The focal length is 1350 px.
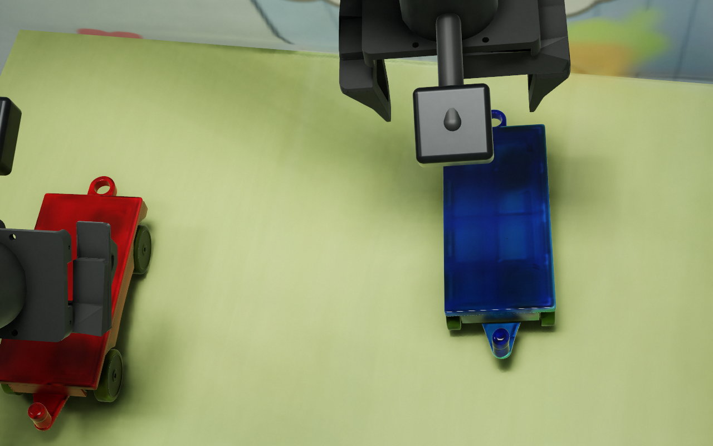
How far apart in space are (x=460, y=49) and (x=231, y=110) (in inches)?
14.09

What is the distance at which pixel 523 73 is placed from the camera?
0.783 m

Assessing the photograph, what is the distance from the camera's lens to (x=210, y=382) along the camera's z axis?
0.937 metres

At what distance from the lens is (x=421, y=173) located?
101.0 cm

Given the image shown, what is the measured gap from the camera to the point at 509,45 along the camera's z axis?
764 mm

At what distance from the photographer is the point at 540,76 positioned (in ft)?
2.574

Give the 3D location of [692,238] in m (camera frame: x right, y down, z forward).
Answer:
(0.238, 0.011, 0.953)

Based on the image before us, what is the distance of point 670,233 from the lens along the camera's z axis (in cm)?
95.7

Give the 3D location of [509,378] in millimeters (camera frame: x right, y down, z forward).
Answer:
(104, 105, 912)

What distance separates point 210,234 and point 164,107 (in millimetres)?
130

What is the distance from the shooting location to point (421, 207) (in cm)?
99.4

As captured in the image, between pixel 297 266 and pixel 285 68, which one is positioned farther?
pixel 285 68

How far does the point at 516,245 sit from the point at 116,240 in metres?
0.283

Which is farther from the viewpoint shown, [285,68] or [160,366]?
[285,68]

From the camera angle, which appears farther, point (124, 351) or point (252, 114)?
point (252, 114)

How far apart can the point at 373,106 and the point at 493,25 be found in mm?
100

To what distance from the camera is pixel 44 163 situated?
3.471 feet
